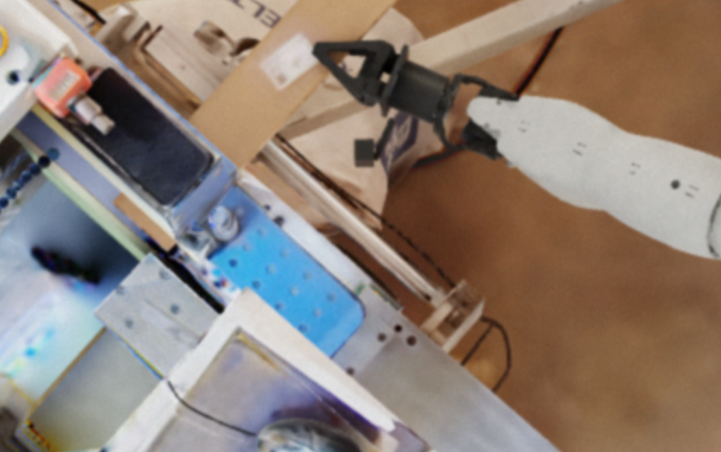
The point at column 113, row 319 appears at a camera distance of 9.9 feet.
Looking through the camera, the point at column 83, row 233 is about 10.9 feet away.
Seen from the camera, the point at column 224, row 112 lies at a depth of 10.0 feet.
